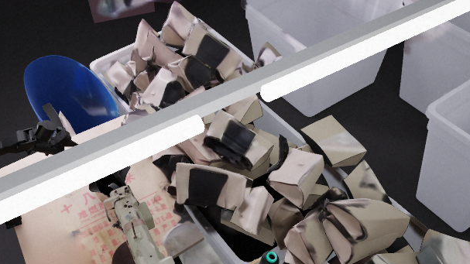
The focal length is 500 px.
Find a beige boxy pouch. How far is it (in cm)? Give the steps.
Pixel: (220, 135)
Edges: (209, 126), (262, 163)
Apparent size = √((262 − 209)² + (163 − 126)²) = 65 px
Actual size ≈ 27.6 cm
Distance = focal length × actual size / apparent size = 500 × 27.6 / 65 = 212.3 cm
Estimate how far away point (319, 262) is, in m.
1.744
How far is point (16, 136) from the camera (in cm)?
185.4
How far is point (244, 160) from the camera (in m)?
2.100
